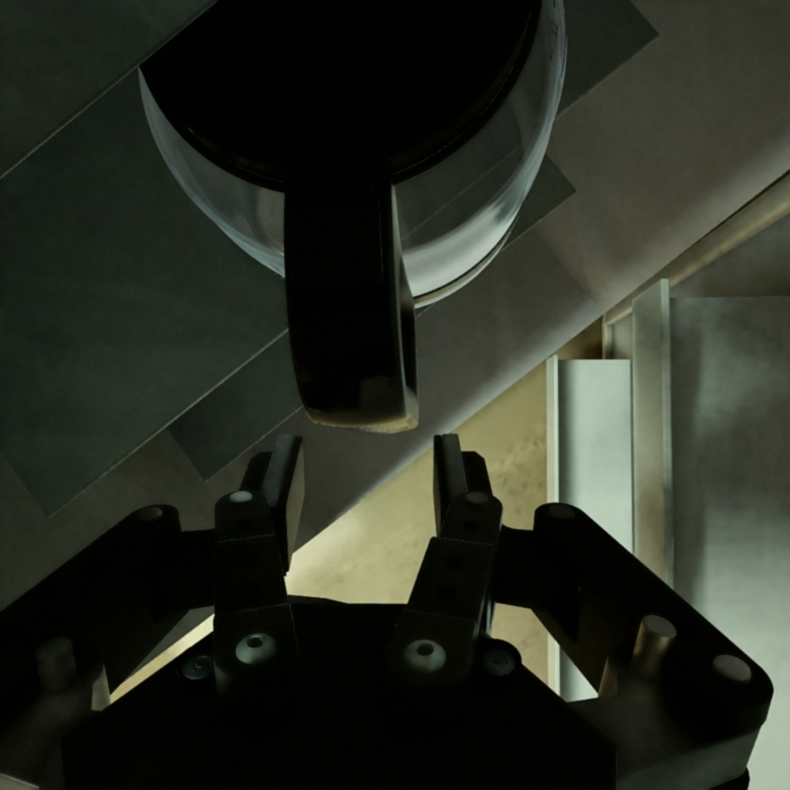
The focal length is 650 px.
Q1. Lateral offset direction of point (214, 5) relative to the TCP: left or right?
A1. left

Q2. Does point (714, 506) lie left or right of the jaws?
A2. right

Q3. Lateral offset direction of point (76, 278) relative to the TCP: left or right?
A3. left

Q4. how much further forward from fingertips to point (714, 506)
Answer in cm. No need to be exact.
A4. 12cm

Q5. How much more must the gripper move forward for its fingers to be level with point (76, 278) (cm)? No need to be exact.
A5. 17cm

Q6. Along the approach axis only, how far from the fingertips to point (214, 5) (cm)? No need to be exact.
A6. 3cm

